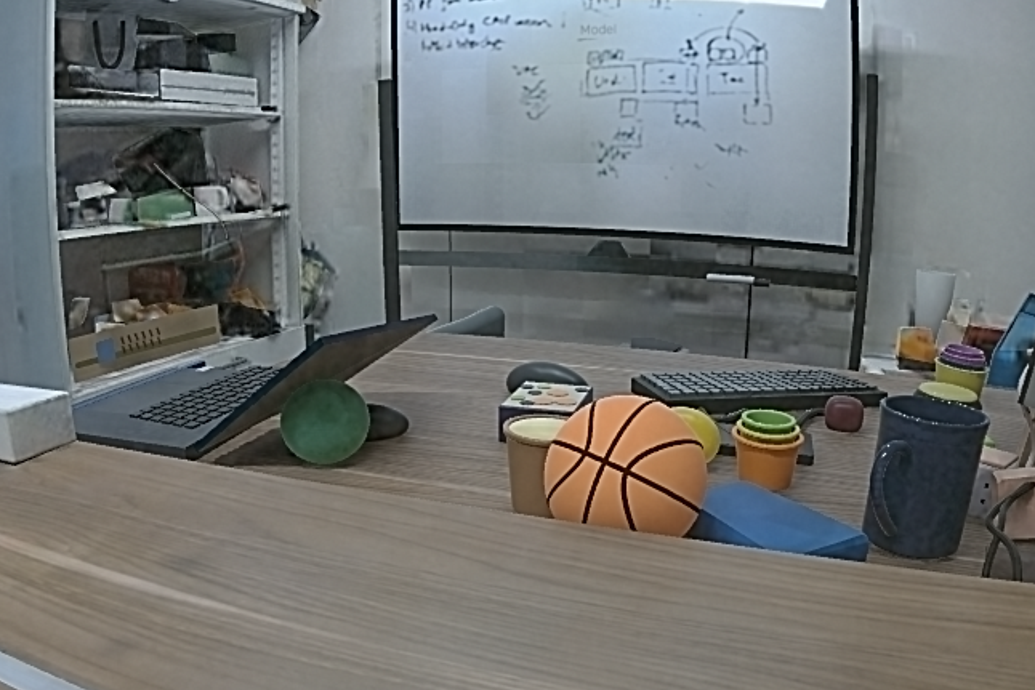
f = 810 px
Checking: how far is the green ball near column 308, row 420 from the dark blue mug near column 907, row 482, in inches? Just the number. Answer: 19
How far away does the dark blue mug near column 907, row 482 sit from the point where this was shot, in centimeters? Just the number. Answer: 51
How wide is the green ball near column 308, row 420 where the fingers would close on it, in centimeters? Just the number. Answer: 8
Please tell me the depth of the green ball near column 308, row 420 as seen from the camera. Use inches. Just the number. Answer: 27
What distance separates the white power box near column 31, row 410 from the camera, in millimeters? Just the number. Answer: 600
